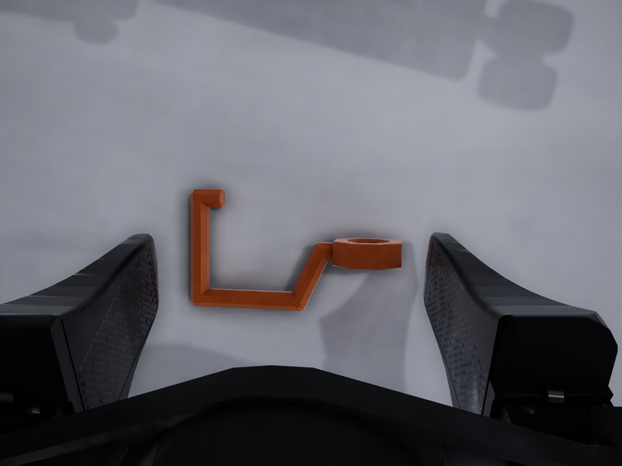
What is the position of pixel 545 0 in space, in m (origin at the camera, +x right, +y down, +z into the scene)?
(0.079, -0.078, 0.203)

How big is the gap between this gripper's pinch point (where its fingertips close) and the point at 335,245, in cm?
1.5

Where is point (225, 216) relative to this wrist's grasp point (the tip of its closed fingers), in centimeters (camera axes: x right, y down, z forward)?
(-2.3, -1.6, 1.7)

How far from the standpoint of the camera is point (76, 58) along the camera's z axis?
8.09 inches

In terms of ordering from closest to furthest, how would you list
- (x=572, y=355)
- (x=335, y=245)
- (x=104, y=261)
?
(x=572, y=355) < (x=104, y=261) < (x=335, y=245)

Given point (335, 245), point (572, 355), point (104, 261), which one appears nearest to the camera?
point (572, 355)

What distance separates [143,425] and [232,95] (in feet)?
0.43

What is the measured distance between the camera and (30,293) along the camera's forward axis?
8.36 inches

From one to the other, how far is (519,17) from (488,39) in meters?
0.01

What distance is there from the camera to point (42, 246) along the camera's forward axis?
0.692ft

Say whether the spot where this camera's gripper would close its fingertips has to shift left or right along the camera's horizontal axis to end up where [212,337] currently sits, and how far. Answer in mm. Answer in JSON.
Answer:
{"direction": "left", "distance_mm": 29}

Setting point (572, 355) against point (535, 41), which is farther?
point (535, 41)

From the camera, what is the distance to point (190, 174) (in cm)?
20.9

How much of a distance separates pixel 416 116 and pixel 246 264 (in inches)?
3.05

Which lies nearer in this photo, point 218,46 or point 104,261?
point 104,261

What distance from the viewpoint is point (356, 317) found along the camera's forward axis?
0.21 m

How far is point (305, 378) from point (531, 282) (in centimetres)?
13.4

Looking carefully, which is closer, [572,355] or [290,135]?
[572,355]

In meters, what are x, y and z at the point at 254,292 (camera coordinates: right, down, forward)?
(-0.019, 0.020, 0.203)

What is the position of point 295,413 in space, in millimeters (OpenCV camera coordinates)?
(-3, 29, 97)

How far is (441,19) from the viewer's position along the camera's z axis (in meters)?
0.20

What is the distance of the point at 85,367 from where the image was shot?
13.4 centimetres

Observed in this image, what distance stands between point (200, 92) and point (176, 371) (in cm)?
9.7

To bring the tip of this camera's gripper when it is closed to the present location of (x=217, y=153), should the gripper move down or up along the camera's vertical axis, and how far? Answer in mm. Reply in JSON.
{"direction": "up", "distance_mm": 38}

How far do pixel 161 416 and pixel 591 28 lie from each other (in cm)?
18.6

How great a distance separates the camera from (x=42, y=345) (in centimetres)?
11.9

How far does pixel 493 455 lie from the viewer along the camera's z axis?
104mm
